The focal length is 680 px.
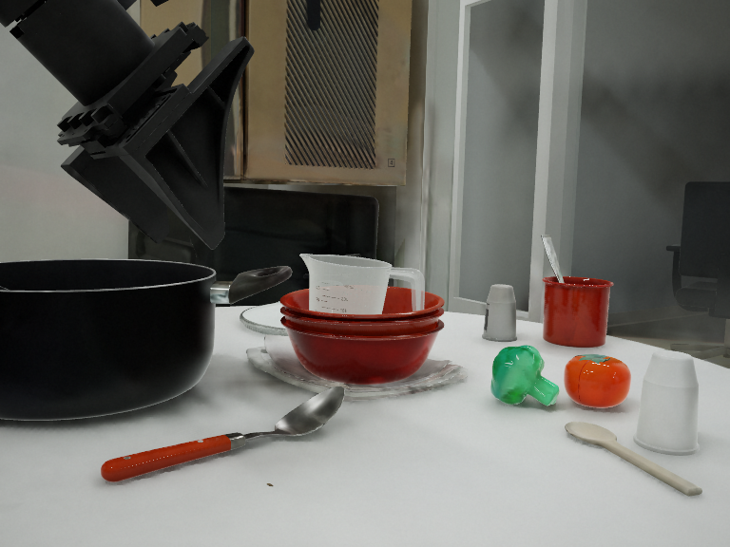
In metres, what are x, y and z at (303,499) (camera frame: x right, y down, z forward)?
(-0.037, 0.136, 0.406)

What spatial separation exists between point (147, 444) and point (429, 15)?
105.8cm

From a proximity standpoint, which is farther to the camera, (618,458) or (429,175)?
(429,175)

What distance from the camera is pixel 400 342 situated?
0.610 m

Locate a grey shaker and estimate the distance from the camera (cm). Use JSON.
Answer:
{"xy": [503, 301], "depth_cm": 86.8}

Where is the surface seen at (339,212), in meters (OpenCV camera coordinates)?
(-0.048, -0.118, 1.298)

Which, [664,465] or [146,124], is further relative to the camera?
[664,465]

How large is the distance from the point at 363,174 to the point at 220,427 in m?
0.772

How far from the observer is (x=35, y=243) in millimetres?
1639

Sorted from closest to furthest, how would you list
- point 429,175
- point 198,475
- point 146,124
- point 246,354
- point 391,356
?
point 146,124 < point 198,475 < point 391,356 < point 246,354 < point 429,175

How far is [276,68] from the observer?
1.115m

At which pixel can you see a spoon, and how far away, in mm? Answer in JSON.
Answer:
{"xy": [289, 425], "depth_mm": 526}

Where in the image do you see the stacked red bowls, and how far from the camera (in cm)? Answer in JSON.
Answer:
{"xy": [385, 331], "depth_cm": 60.4}

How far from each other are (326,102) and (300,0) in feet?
0.554

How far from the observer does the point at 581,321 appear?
33.04 inches

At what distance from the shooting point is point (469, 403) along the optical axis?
1.990 feet

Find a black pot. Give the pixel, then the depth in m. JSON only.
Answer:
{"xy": [72, 339], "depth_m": 0.504}

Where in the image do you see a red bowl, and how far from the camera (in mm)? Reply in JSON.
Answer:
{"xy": [391, 362], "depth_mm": 617}

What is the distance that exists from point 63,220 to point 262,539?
1505 mm

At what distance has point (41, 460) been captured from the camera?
0.454 metres

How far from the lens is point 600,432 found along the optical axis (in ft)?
1.735

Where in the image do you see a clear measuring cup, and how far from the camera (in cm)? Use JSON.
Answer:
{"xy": [337, 283], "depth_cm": 63.6}

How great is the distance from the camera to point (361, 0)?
118.5cm
